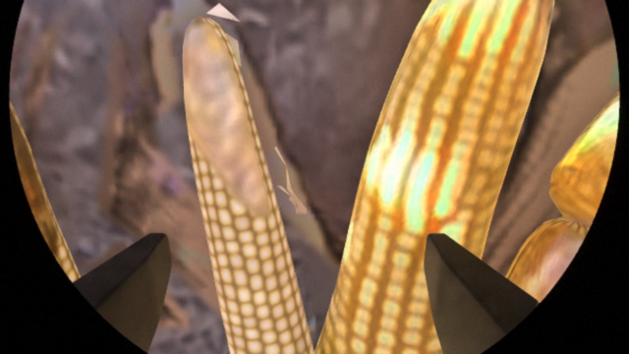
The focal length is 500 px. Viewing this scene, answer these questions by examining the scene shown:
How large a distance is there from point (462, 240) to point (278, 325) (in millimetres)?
81

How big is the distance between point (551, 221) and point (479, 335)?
0.13 m

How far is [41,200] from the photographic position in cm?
20.7

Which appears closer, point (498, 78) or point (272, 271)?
point (498, 78)

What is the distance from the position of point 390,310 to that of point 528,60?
3.89 inches

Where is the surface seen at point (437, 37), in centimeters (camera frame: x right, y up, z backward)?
(4.3, 4.8, -17.4)

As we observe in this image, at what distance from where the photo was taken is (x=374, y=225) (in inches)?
7.16

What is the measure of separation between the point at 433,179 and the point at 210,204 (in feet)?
0.28

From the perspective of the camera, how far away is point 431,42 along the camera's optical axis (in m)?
0.18

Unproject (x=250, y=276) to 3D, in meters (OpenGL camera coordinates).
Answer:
(-0.025, -0.039, -0.197)

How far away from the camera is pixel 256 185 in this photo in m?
0.20

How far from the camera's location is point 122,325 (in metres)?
0.10

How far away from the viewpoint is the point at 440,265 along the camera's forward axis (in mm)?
109

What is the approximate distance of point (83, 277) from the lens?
99mm

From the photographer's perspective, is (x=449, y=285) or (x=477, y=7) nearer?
(x=449, y=285)

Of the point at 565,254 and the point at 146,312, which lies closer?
the point at 146,312

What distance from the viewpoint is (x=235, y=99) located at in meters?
0.19

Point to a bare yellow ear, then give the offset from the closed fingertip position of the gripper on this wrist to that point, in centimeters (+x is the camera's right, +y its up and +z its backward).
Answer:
(240, 203), offset (-2.4, 0.9, -6.7)
